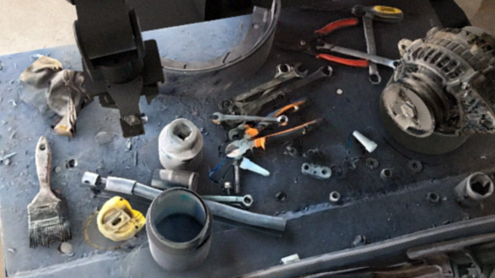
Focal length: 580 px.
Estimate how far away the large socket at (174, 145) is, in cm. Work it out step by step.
Physical span ≈ 6.3 cm
Opposite edges: (158, 145), (203, 145)
Span in the image = 203 - 158 = 45 px
Distance = focal length * physical span / span in the image = 580 * 6.3 / 45 = 81.2 cm
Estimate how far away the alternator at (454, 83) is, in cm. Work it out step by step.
Physical span ≈ 14.1 cm
Opposite edges: (454, 28), (454, 130)
Span in the image = 130 - 28 = 102 px
Distance = focal length * physical span / span in the image = 580 * 14.1 / 102 = 80.2 cm
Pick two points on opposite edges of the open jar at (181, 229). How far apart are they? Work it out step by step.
Physical span ≈ 8.0 cm
Opposite edges: (146, 229), (212, 229)
Span in the image = 212 - 146 = 66 px
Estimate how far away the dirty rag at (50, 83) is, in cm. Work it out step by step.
Physical span ≈ 10.9 cm
Opposite edges: (31, 64), (79, 112)
Span in the image = sqrt((79 - 31)^2 + (112 - 64)^2) = 68 px
Distance = focal length * physical span / span in the image = 580 * 10.9 / 68 = 93.0 cm
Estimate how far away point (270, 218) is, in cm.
80.3
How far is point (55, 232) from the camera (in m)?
0.792
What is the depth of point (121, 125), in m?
0.699
